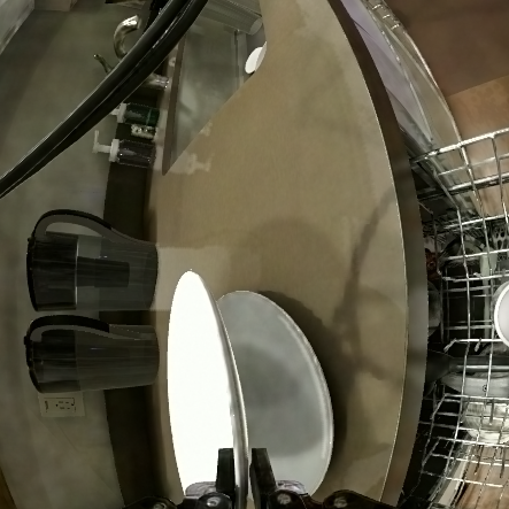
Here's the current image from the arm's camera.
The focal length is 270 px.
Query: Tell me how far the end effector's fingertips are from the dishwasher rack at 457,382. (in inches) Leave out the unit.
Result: 16.8
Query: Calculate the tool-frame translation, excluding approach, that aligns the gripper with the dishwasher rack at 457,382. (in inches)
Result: 14.5 to the right; 2.5 down
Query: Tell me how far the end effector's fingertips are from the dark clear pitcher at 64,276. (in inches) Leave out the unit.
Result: 17.6
